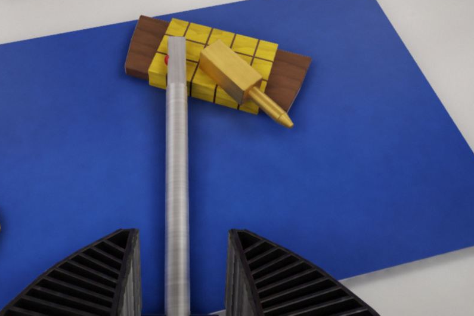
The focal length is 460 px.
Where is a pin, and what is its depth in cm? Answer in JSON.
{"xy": [215, 55], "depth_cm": 17.1}
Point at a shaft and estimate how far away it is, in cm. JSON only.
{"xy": [175, 260], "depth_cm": 14.4}
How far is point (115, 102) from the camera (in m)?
0.185
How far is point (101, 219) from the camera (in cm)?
16.1
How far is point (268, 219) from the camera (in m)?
0.160
